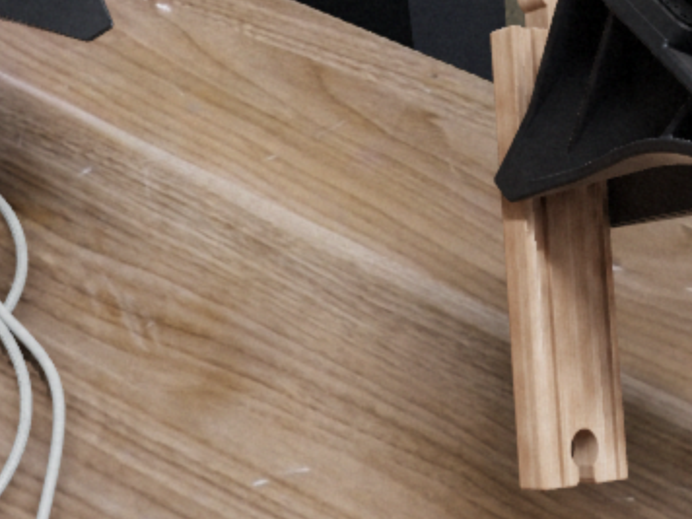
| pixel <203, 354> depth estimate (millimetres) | 620 |
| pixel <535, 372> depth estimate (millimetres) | 454 |
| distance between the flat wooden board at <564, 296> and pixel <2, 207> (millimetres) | 310 |
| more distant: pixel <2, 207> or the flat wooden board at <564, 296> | pixel <2, 207> |
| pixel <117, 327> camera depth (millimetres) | 633 |
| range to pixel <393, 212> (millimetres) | 648 |
